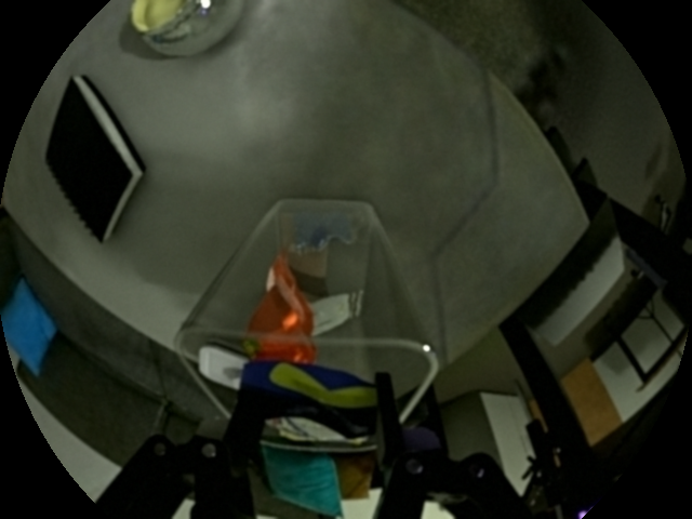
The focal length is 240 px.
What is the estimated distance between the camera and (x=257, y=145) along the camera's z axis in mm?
173

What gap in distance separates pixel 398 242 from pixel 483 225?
9.2 centimetres

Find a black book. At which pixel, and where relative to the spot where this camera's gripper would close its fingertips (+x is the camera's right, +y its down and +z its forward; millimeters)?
(105, 174), offset (-233, -141, 48)

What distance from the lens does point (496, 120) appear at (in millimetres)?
158

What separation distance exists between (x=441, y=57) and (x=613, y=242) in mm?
735

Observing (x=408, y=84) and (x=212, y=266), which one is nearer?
(x=408, y=84)

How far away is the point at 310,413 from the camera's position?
80mm

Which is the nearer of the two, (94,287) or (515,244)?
(515,244)

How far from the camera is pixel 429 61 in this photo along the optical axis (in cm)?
13.5

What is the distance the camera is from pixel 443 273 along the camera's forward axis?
0.806ft

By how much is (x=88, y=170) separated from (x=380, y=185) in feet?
1.035

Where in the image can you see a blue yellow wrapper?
(313, 388)

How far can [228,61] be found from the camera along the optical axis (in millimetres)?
130

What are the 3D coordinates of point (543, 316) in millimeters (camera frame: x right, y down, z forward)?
(554, 159, 505)

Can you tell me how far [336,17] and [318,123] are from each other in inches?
3.64

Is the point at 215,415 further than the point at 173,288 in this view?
Yes

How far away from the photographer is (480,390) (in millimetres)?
1417

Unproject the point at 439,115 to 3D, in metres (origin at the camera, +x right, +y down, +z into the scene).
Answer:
(0.075, -0.116, 0.160)

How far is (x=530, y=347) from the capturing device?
539 millimetres
